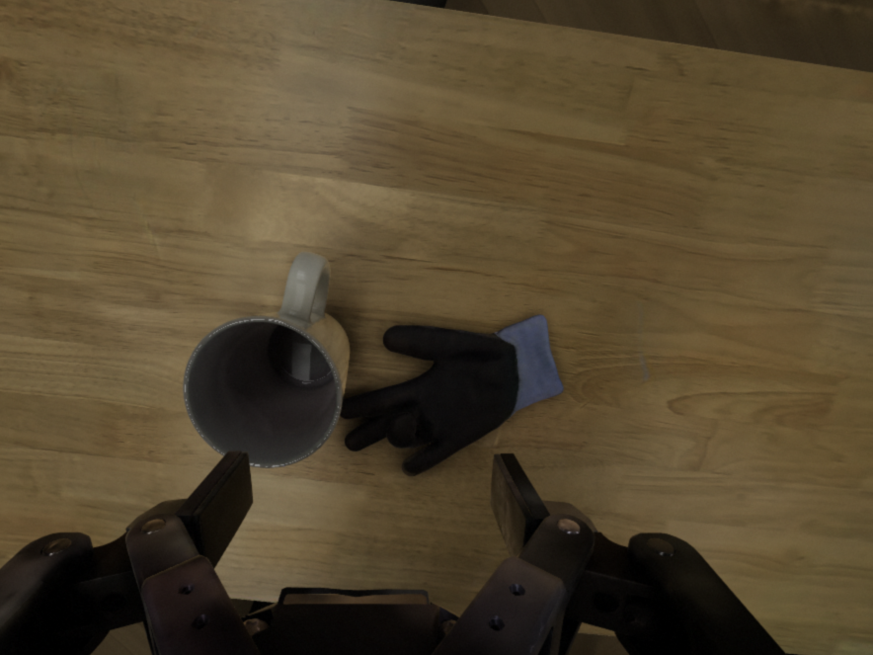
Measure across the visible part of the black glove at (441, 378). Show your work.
True span ≈ 19.1 cm
Endpoints: (346, 434), (545, 319)
Apparent span = √((545 - 346)² + (434 - 319)²) = 230 px
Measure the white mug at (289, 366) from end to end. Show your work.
True span ≈ 12.0 cm
Endpoints: (205, 442), (339, 323)
Apparent span = √((339 - 205)² + (442 - 323)²) = 179 px
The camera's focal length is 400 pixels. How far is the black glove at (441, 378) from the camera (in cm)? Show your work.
Distance from the camera = focal length × true span / apparent span = 400 × 19.1 / 230 = 33.2 cm
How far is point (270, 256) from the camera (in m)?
0.32
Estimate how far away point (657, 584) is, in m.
0.08
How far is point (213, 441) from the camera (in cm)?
21.8
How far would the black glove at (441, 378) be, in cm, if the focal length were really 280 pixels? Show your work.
Distance from the camera = focal length × true span / apparent span = 280 × 19.1 / 230 = 23.3 cm
